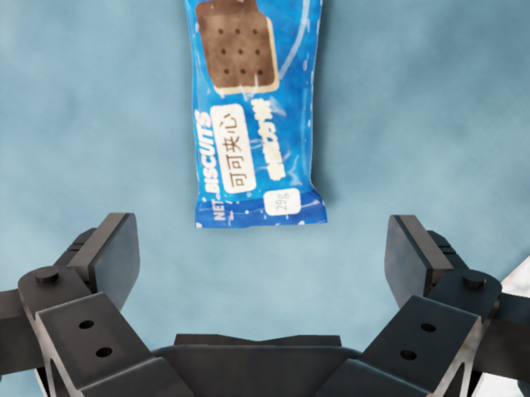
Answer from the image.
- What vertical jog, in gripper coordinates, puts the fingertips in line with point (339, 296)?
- 7.2 cm down
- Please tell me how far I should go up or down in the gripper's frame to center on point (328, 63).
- 4.7 cm up
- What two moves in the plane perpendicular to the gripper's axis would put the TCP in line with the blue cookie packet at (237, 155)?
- 1.1 cm left, 1.2 cm up
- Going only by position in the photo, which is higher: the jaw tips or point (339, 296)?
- The jaw tips
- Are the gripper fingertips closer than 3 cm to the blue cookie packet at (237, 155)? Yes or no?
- No
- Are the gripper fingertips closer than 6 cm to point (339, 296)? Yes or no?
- No
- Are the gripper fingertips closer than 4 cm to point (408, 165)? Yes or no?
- No
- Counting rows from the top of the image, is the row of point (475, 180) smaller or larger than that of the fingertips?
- Smaller
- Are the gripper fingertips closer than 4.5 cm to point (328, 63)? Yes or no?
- No
